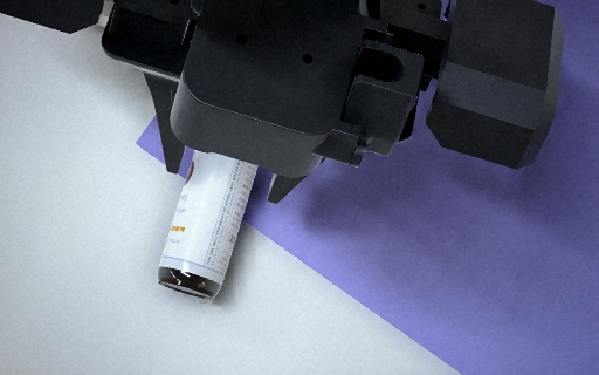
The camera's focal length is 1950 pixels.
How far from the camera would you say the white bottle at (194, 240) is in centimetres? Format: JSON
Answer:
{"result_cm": 70.2}
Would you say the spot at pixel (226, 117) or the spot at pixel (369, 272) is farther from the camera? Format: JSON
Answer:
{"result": "spot at pixel (369, 272)"}
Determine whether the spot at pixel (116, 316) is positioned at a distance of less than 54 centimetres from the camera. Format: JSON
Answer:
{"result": false}
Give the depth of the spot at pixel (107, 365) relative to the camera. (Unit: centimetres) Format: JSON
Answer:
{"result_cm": 71.4}
